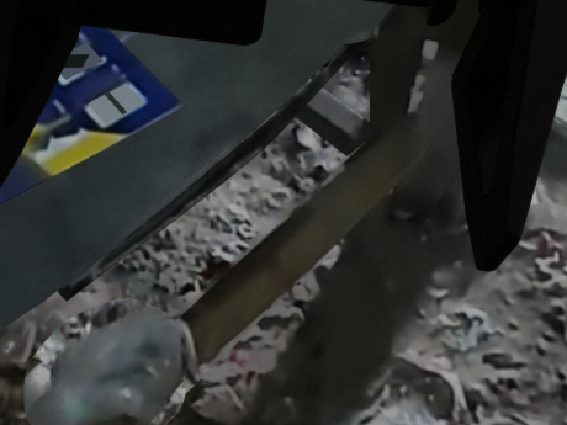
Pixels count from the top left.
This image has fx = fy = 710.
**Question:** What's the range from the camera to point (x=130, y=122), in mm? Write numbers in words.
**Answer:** three hundred sixty-three millimetres

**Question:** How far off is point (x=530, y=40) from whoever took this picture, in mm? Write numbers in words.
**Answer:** one hundred thirty-eight millimetres

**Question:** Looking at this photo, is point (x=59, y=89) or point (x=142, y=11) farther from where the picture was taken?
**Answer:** point (x=59, y=89)

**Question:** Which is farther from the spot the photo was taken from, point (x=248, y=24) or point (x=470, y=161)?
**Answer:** point (x=248, y=24)

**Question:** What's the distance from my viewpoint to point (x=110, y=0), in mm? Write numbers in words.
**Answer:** one hundred ninety-two millimetres

